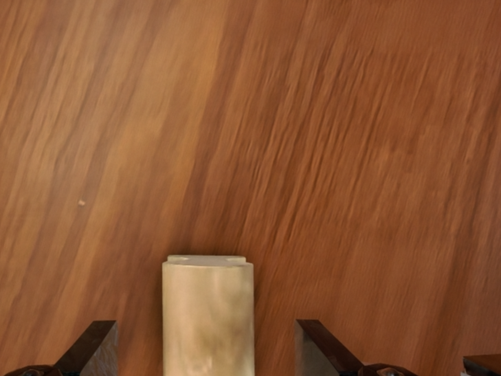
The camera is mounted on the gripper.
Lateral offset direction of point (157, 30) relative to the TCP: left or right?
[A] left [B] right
A
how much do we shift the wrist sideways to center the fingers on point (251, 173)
Right by 2.0 cm
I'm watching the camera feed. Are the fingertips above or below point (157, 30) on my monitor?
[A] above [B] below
B
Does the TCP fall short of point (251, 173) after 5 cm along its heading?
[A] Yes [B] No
B
